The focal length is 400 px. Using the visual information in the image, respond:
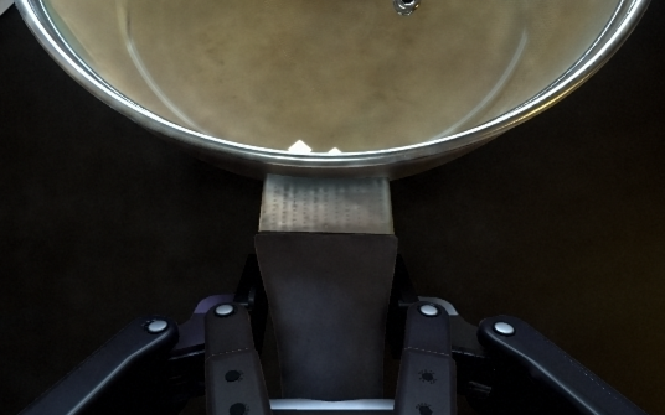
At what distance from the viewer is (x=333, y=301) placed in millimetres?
120

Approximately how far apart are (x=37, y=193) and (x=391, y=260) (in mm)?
225

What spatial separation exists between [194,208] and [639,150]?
0.28 meters

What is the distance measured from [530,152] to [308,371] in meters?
0.21

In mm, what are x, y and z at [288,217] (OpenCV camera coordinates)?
(-15, 4, 134)

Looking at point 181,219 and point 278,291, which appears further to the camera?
point 181,219

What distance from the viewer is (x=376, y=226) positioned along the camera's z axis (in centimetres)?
13.4

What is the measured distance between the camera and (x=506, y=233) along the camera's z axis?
0.24 meters

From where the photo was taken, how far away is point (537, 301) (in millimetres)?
229

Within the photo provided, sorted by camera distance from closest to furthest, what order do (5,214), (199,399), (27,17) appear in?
(27,17) → (199,399) → (5,214)

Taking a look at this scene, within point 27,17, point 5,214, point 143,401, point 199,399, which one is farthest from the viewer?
point 5,214

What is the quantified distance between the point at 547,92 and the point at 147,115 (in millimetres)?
132

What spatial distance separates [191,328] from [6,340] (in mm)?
180

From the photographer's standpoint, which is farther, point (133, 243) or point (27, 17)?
point (133, 243)

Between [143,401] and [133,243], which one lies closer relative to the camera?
[143,401]

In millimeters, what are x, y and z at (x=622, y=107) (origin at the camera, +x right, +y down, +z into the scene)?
(182, -63, 262)

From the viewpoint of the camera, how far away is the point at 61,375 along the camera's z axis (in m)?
0.21

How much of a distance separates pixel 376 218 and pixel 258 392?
73mm

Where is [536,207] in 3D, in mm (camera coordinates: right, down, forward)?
(121, 1, 243)

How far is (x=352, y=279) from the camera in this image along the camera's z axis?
0.12m

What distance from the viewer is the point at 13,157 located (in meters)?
0.24

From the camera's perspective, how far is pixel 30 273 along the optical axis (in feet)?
0.73

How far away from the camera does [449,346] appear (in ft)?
0.33
